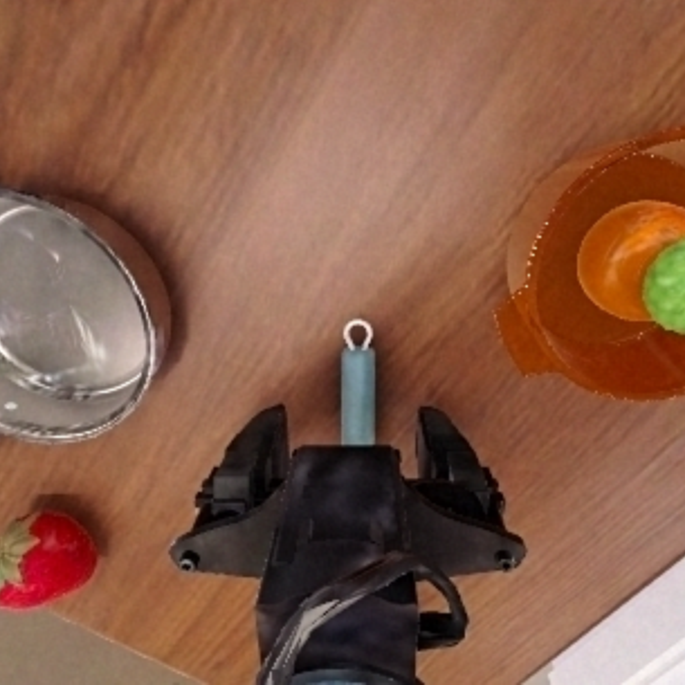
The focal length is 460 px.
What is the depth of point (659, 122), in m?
0.157
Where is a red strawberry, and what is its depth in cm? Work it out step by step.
Pixel: (34, 576)
Opposite edges: (12, 519), (53, 601)
Size in pixels = √((53 - 12)² + (601 - 519)²) = 92 px
Physical size ≈ 4.2 cm
Depth = focal length × physical size / size in pixels = 460 × 4.2 / 92 = 21.0 cm
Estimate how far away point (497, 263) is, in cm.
17.6
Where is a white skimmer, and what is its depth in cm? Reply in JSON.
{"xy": [362, 430], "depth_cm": 18.5}
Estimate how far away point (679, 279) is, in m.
0.129
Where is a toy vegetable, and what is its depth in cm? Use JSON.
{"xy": [681, 259], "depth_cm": 12.9}
